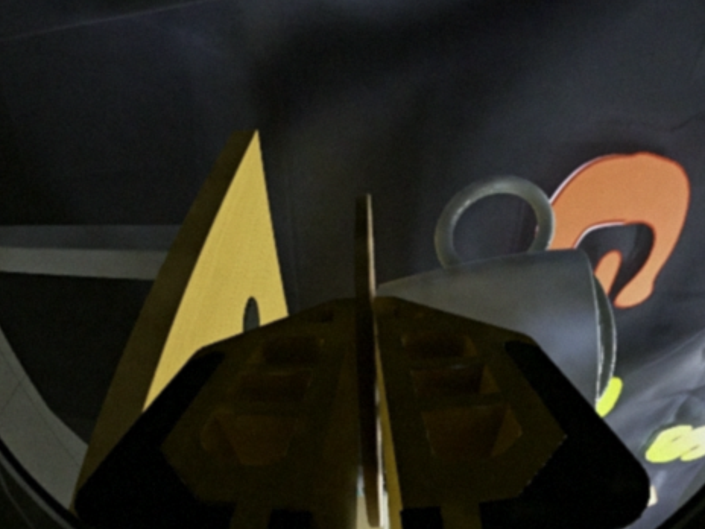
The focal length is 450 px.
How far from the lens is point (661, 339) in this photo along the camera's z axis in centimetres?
74.5

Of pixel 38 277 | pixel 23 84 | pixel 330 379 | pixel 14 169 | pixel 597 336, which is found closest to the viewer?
pixel 330 379

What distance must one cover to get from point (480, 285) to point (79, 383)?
1.112 m

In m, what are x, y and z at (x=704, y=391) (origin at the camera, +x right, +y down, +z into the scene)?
(0.915, 0.349, 0.893)

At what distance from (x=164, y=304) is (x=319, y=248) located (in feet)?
1.495

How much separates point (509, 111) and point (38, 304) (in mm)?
952

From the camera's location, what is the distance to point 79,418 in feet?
3.365

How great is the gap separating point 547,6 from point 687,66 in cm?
23.0

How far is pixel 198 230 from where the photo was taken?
1.011 feet

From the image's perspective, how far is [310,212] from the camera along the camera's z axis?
2.196 feet

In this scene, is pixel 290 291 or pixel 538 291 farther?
pixel 290 291

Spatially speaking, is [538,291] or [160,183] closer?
[538,291]

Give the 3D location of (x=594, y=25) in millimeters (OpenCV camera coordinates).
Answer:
(284, -279, 421)

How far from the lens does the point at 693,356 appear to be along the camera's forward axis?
78.3cm

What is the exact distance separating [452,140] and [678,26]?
0.343 meters

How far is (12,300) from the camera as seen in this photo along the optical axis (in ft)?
2.602

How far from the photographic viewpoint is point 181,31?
20.23 inches

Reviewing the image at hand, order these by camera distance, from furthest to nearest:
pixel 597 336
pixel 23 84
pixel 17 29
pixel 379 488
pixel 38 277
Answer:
pixel 38 277, pixel 23 84, pixel 17 29, pixel 597 336, pixel 379 488

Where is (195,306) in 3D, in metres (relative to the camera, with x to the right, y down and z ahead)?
(-0.102, 0.028, 0.280)

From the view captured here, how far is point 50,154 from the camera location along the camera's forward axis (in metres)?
0.613

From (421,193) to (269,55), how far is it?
0.276 metres

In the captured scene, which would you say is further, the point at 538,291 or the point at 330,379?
the point at 538,291

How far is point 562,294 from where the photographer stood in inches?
4.55
